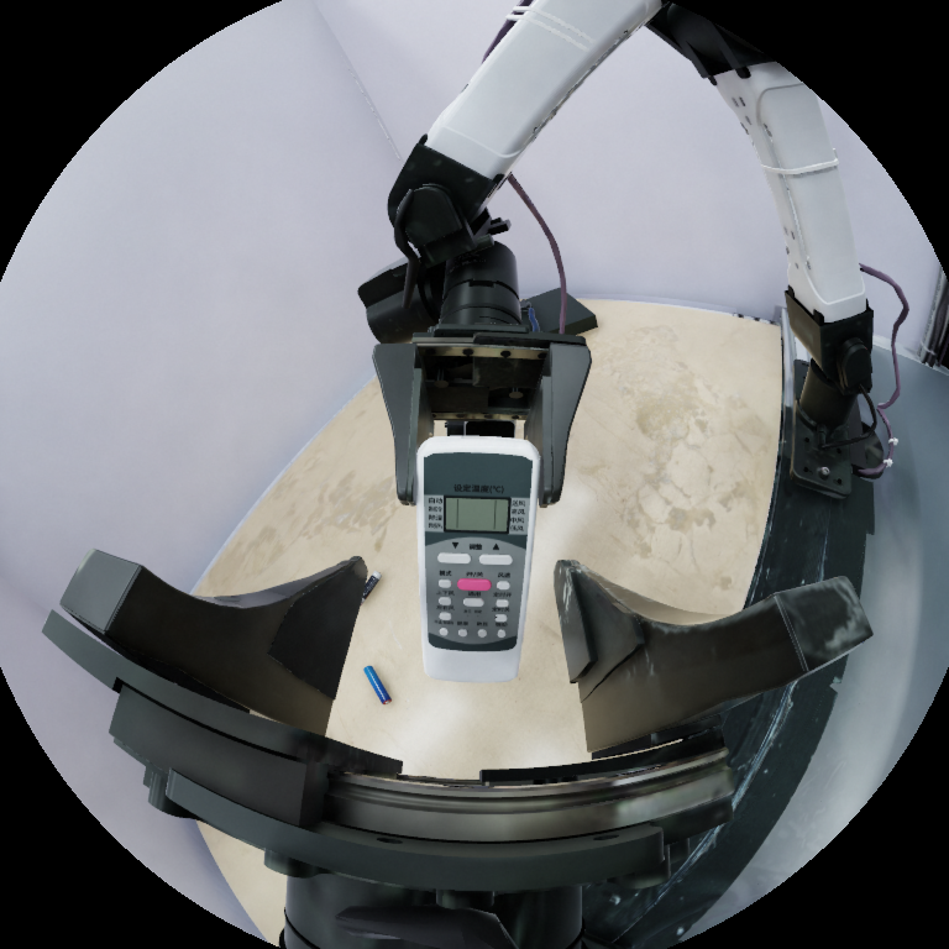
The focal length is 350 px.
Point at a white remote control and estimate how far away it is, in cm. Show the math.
Position in the image: (497, 517)
Endpoints: (417, 559), (532, 559)
Apparent span = 532 - 417 = 115 px
Actual span: about 5.2 cm
Distance from the camera = focal length * actual span / apparent span = 350 * 5.2 / 115 = 15.8 cm
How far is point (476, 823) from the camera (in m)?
0.02
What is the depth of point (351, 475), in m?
0.51
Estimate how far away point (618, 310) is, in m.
0.54
